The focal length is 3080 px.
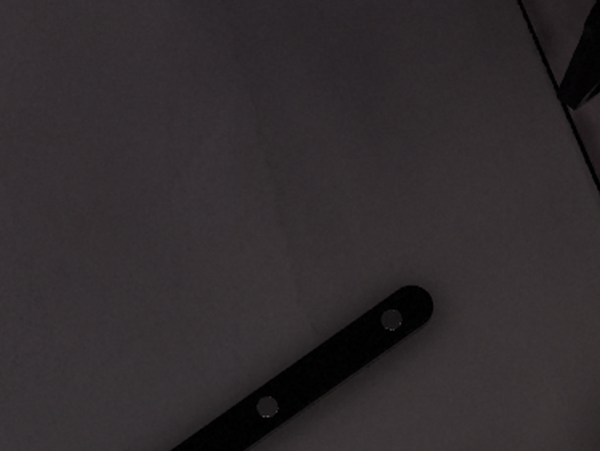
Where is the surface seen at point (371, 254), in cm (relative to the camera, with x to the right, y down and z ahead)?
(2.2, 0.9, 94.1)

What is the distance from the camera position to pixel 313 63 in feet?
3.142

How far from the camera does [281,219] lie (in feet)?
3.102

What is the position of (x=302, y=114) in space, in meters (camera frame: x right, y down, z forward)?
(0.001, -0.034, 0.954)

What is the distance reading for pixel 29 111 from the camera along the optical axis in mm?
959

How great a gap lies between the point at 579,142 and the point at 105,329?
169mm

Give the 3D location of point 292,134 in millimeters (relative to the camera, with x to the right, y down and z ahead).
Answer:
(-2, -28, 952)

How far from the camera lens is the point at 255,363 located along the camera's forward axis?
0.934 meters

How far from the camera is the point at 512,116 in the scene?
0.950 meters

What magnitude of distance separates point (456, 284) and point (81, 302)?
11.5 centimetres

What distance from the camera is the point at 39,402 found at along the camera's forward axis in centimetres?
93.5

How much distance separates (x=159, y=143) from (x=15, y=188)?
0.047 meters

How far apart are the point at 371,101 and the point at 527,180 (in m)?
0.054

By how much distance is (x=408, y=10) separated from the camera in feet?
3.151

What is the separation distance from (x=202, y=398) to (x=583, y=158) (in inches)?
5.43

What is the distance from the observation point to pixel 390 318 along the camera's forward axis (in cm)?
92.9

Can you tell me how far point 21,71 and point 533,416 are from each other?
0.632 feet

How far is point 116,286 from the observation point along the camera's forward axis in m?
0.943
